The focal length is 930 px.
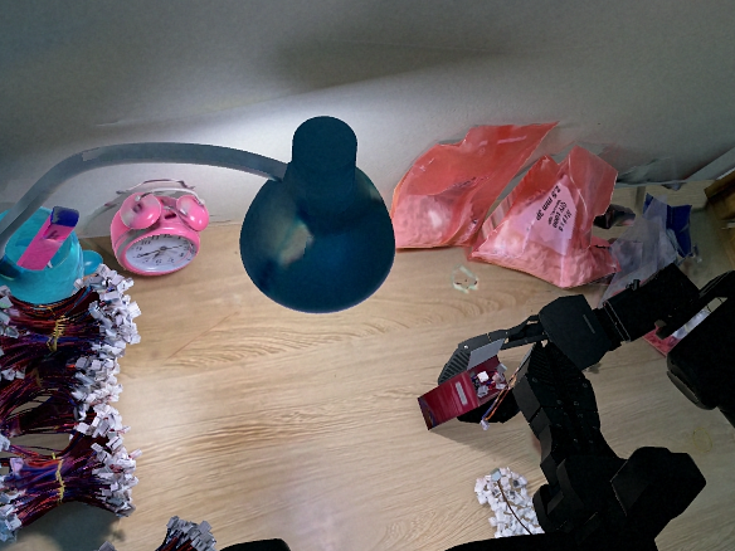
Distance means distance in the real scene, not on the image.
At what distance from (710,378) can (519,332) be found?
20.3cm

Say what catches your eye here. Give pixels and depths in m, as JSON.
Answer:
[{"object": "pink alarm clock", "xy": [162, 233], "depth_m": 0.910}]

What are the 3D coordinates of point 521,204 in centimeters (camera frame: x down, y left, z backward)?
(-8.9, -19.2, -116.4)

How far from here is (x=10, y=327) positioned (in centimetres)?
75.0

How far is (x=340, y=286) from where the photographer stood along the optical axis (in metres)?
0.70

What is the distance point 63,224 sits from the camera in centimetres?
80.3

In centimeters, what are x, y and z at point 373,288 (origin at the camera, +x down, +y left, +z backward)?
(1.0, -0.4, -73.0)

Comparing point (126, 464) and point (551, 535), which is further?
point (126, 464)

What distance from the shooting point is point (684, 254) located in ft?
4.34

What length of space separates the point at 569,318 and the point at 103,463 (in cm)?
50.1

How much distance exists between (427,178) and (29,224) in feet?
1.43

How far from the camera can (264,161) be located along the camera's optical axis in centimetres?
65.0

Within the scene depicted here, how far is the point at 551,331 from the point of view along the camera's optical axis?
1.00 metres

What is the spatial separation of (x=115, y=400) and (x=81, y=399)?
0.126 feet

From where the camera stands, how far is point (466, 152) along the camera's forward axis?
1.02 meters

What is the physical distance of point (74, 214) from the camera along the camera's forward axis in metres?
0.80

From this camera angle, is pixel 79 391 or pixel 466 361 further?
pixel 466 361

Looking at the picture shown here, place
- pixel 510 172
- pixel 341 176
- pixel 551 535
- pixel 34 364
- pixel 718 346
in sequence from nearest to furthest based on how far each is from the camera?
pixel 341 176 < pixel 551 535 < pixel 34 364 < pixel 718 346 < pixel 510 172
